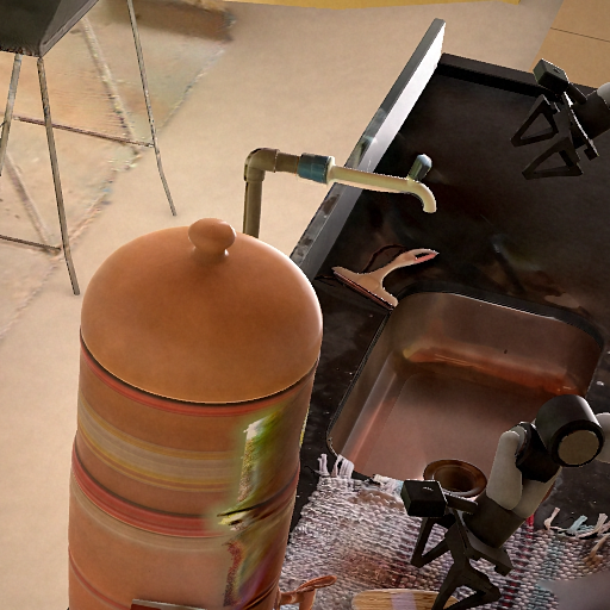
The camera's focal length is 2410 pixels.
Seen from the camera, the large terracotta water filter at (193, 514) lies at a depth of 2.32 meters.
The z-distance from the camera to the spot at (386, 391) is 3.37 meters.
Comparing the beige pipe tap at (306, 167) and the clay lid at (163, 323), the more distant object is the beige pipe tap.
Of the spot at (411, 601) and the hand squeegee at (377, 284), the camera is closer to the spot at (411, 601).
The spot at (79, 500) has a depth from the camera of 2.38 meters.
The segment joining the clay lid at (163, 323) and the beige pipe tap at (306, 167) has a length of 0.89 meters.
